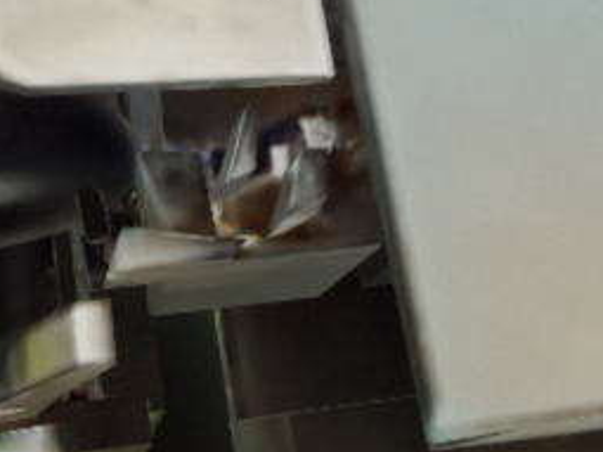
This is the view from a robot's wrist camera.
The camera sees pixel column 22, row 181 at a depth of 20.5 centimetres.
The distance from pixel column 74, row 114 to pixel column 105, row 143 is 0.9 centimetres.
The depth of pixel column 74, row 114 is 19.6 centimetres.
